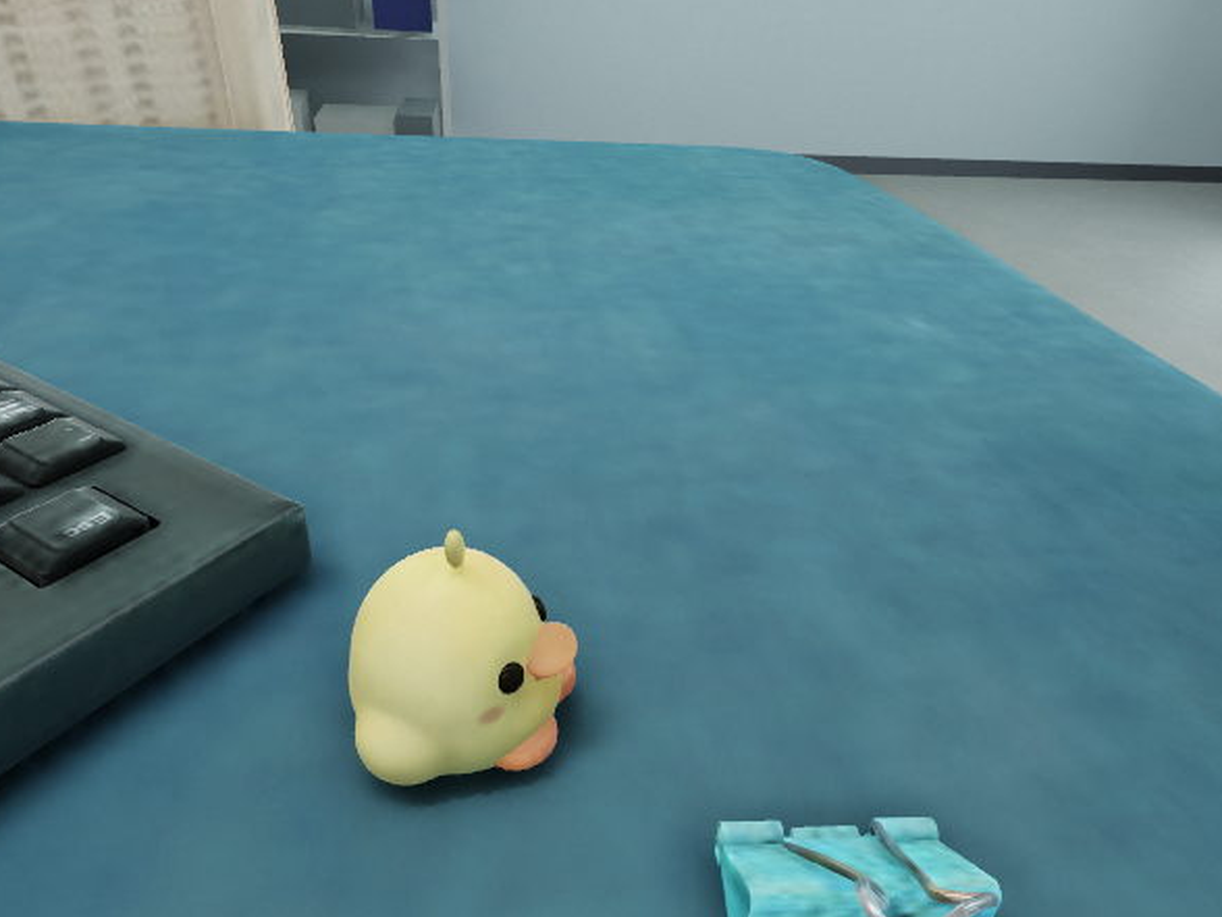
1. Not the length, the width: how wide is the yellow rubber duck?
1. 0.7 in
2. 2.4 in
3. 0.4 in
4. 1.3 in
4
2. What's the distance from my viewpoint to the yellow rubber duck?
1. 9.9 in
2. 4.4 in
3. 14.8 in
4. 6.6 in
2
